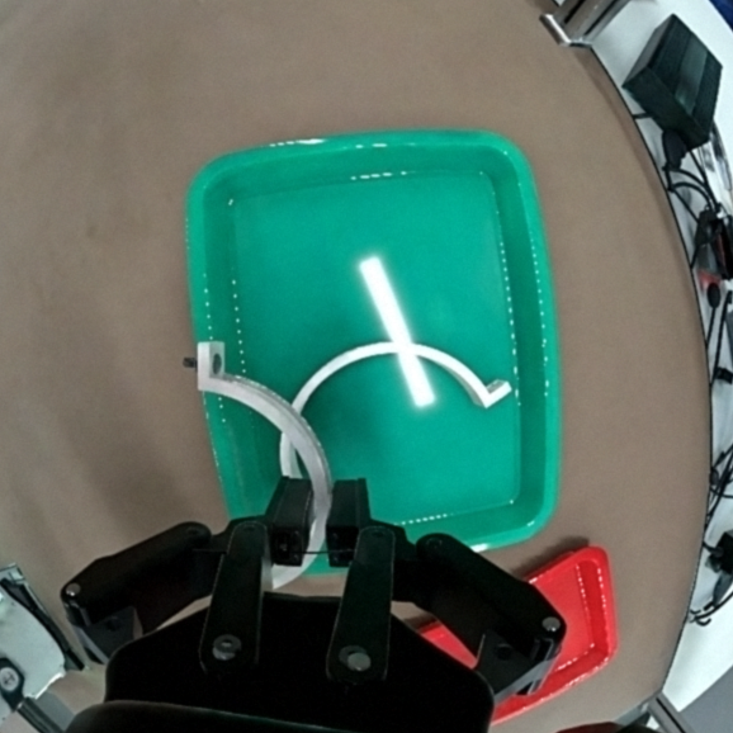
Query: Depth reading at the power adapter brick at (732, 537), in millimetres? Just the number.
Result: 303
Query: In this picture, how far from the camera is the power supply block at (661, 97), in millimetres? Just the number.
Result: 228
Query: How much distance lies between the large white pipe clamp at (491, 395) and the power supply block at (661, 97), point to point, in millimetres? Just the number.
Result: 406
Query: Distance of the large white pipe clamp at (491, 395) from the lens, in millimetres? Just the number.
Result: 252
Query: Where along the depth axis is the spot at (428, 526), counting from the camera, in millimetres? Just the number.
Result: 278
